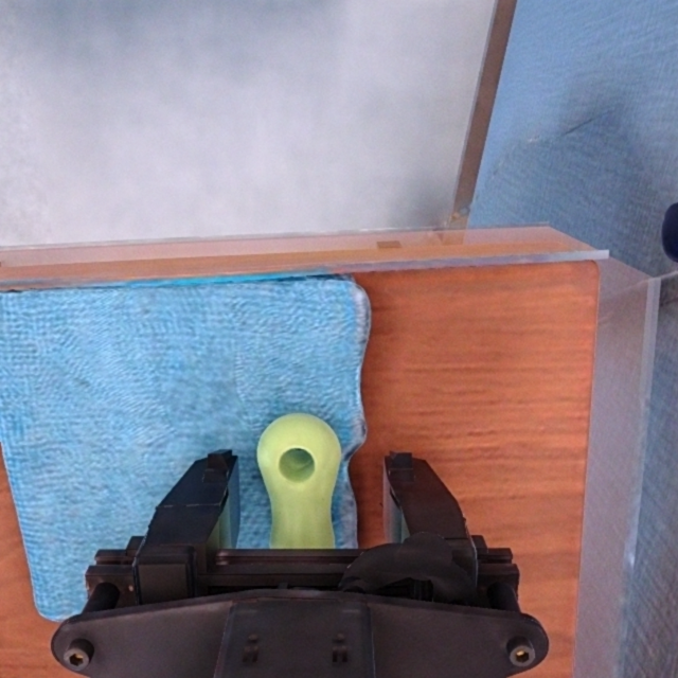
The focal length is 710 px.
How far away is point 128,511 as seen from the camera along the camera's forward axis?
21.1cm

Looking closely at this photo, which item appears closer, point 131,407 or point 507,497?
point 131,407

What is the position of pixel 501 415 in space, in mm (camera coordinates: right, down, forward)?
(49, 23, 213)

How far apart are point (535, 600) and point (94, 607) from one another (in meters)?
0.14

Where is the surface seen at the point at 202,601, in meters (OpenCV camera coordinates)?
(-0.028, 0.053, 0.143)

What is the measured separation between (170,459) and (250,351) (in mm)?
41

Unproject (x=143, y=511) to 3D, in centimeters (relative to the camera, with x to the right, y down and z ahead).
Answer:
(-5.8, 5.1, 21.1)

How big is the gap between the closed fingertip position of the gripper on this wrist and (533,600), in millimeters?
86

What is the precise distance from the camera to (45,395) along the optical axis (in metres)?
0.20

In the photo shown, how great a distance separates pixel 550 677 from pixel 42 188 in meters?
0.85

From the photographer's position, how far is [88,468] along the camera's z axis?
0.678 ft

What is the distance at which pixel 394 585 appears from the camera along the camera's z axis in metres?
0.16

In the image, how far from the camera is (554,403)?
0.21m

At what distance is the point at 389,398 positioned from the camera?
21.2cm

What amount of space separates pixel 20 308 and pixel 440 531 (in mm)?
126

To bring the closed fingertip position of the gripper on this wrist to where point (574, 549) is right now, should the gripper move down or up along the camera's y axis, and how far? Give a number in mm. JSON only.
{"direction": "down", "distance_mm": 23}

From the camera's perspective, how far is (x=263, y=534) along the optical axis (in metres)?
0.21

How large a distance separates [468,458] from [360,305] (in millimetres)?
62

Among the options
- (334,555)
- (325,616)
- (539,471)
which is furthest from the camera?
(539,471)

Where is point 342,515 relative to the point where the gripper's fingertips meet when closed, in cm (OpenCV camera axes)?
(0.9, 0.8, 0.3)

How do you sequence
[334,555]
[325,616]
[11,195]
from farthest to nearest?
[11,195]
[334,555]
[325,616]

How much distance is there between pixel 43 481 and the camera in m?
0.21

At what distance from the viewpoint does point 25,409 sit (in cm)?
20.2

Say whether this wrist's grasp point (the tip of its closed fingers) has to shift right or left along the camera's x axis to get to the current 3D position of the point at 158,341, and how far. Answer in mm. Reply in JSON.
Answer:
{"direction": "left", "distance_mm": 42}

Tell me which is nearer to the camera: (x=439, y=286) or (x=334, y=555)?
(x=334, y=555)

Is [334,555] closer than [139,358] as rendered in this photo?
Yes

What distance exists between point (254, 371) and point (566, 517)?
11.0 cm
